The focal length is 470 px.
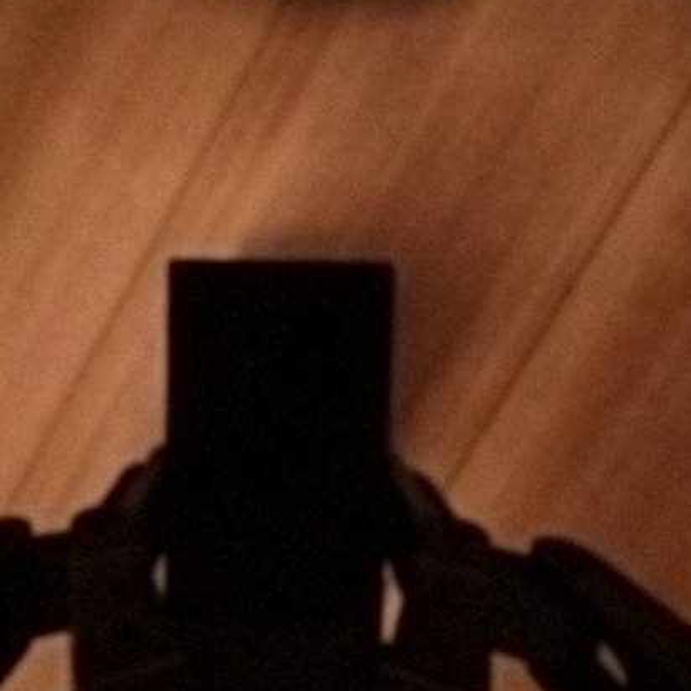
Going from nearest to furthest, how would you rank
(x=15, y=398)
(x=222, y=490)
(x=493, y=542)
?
(x=222, y=490), (x=15, y=398), (x=493, y=542)

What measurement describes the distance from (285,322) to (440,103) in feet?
0.39

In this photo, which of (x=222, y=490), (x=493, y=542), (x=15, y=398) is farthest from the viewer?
(x=493, y=542)

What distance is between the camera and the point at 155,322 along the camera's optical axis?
0.18m

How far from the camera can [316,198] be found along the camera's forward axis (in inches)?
7.23

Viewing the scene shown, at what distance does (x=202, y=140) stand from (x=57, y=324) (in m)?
0.10

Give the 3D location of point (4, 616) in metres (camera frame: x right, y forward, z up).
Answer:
(-0.065, 0.086, -0.050)

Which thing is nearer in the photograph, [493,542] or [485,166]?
[485,166]

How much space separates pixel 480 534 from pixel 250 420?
0.06 meters

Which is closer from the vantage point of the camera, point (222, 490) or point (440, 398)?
point (222, 490)

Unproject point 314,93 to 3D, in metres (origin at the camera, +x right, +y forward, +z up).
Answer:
(-0.014, 0.175, 0.102)

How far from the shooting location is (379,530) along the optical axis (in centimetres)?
14.1

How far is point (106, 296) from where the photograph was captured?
0.582ft

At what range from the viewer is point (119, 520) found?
97 mm

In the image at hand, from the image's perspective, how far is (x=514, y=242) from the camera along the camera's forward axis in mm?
200

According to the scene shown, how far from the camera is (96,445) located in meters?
0.19

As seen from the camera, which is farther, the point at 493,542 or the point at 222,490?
the point at 493,542

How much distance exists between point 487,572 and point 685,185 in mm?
183

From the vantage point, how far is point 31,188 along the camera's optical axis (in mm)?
164

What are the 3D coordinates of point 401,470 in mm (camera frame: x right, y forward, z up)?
(12, 138, -31)

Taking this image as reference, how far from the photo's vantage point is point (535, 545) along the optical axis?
0.356ft

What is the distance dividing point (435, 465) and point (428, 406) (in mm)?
24

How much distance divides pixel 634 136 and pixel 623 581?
0.17 m
